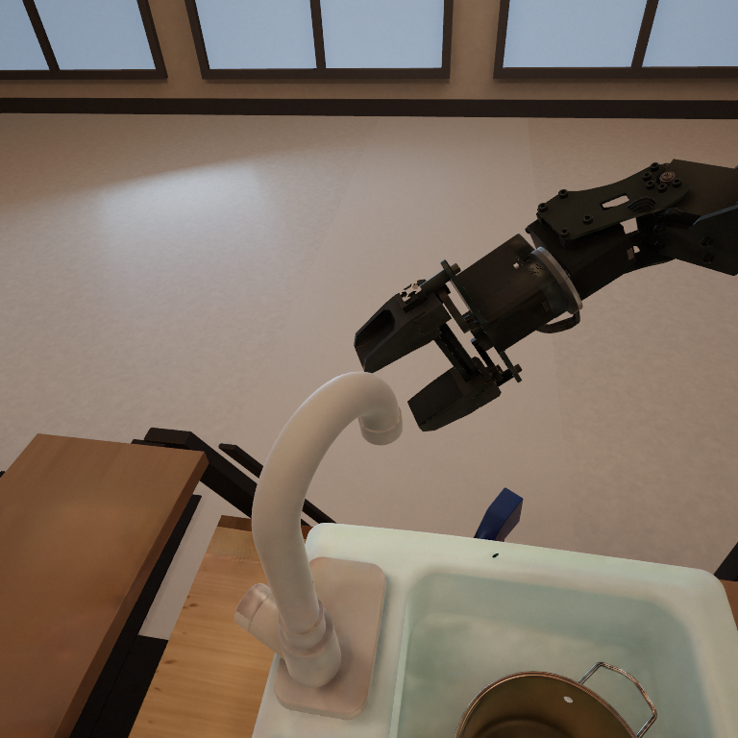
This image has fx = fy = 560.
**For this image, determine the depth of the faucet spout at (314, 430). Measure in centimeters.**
I'd estimate 20.7 cm.

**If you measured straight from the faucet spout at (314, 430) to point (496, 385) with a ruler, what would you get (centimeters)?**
Best guess: 14.6 cm.

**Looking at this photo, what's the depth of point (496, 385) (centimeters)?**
Looks like 31.9 cm.

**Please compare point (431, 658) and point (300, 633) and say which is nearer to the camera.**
Point (300, 633) is closer to the camera.

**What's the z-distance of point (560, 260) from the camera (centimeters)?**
I'd say 28.1 cm.

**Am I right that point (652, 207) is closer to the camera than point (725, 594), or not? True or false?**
True.

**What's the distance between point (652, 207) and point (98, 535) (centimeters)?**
It comes to 39.8 cm.

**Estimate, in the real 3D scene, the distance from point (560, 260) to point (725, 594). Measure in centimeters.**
Straight line: 23.1 cm.

